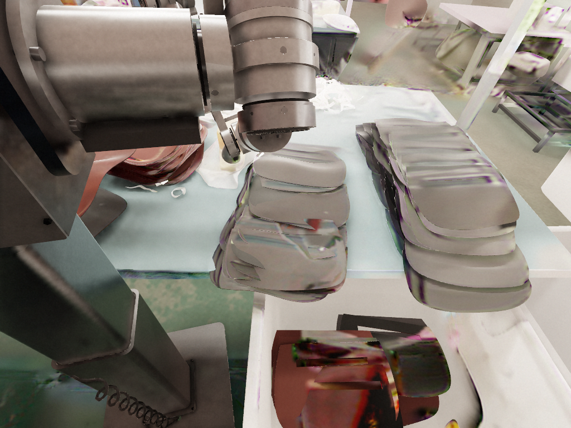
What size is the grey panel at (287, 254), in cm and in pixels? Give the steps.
Real span ≈ 31.6 cm
Edge pixels: (225, 252), (345, 256)
Span in pixels = √((345 - 225)² + (256 - 252)²) = 120 px
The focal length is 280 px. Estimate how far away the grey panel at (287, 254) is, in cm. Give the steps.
Depth = focal length × real span / span in pixels = 280 × 31.6 / 120 = 73.7 cm
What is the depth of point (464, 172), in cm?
82.5
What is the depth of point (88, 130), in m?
0.29
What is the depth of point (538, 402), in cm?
67.0
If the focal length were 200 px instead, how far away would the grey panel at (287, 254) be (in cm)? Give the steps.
Depth = focal length × real span / span in pixels = 200 × 31.6 / 120 = 52.7 cm
